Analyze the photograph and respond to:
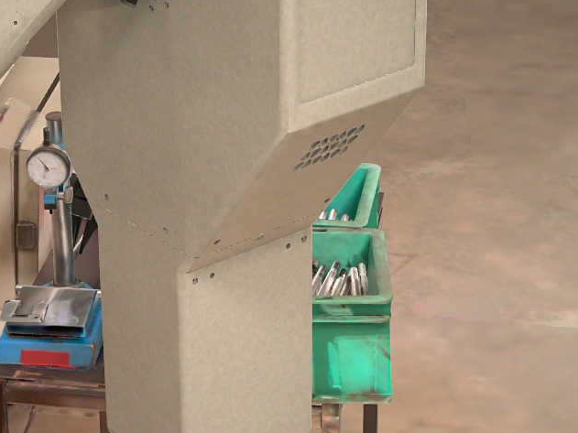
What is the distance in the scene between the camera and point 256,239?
2.281 m

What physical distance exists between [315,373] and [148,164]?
64.0cm

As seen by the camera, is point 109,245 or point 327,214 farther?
point 327,214

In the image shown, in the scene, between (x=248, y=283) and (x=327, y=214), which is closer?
(x=248, y=283)

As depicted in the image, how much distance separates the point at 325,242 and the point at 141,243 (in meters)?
0.644

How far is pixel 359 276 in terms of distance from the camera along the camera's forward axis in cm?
288.0

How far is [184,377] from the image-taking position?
7.562 ft

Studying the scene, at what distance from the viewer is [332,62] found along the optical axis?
204.4cm

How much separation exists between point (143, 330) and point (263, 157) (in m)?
0.346

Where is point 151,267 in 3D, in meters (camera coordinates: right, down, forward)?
(-0.146, 0.054, 2.286)

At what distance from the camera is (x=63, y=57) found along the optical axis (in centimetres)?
229.9

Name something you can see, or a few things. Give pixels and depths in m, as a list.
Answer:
- blue dial gauge stand (79, 318): 2.863 m
- grey metal plate (5, 315): 2.858 m

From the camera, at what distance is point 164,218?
2238 mm

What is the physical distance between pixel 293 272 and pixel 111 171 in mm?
231

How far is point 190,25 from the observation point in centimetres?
209.9

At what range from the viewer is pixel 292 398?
95.50 inches

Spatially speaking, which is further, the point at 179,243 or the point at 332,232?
the point at 332,232

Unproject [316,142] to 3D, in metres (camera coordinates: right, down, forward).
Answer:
(0.027, -0.073, 2.111)
